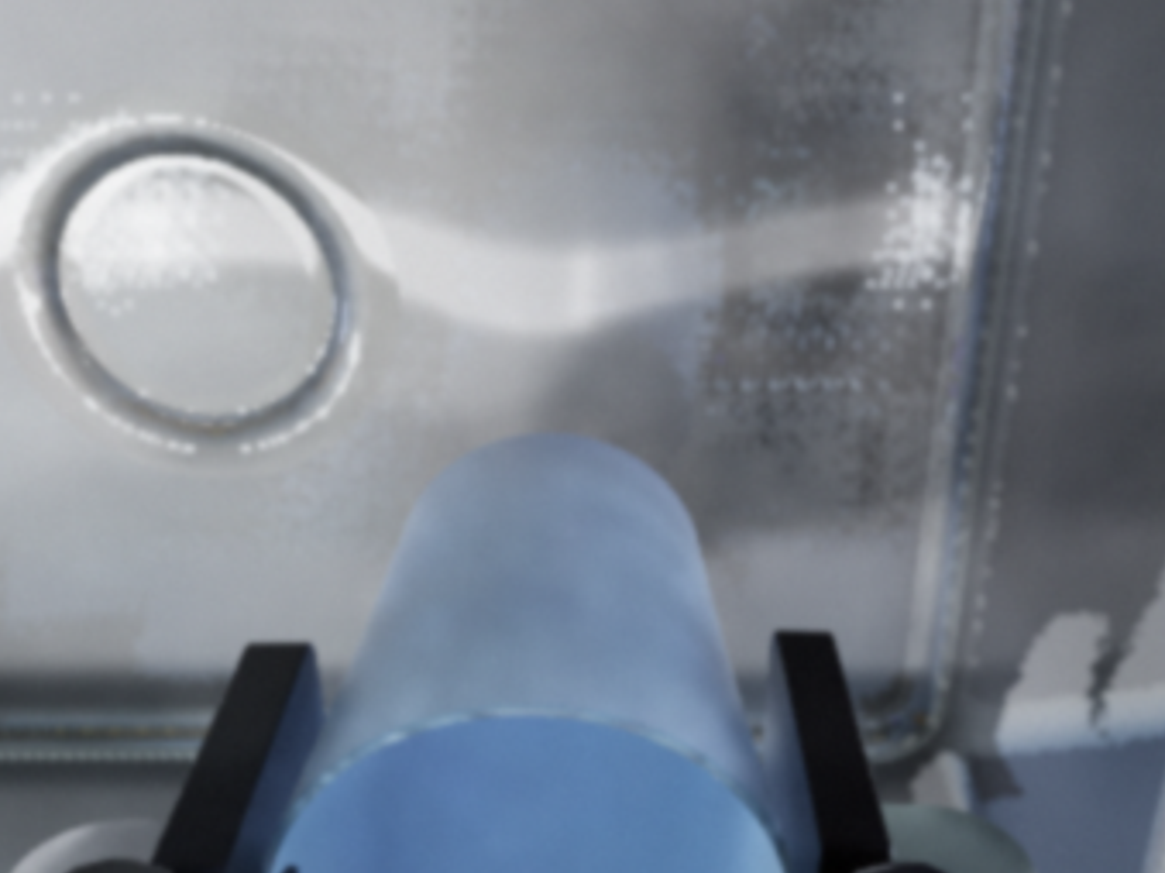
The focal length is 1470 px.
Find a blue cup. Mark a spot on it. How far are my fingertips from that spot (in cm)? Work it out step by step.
Where the fingertips would meet: at (544, 721), depth ≈ 15.4 cm
Blue cup: at (609, 768), depth ≈ 18.1 cm
Forward = object depth − fingertip depth = 18.1 − 15.4 = 2.7 cm
Right of the fingertips ≈ 0.7 cm
Down from the fingertips ≈ 0.8 cm
Straight-line distance = √(forward² + right² + down²) = √(2.7² + 0.7² + 0.8²) = 2.9 cm
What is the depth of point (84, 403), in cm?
20.2
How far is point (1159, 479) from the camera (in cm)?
14.6
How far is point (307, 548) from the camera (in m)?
0.21
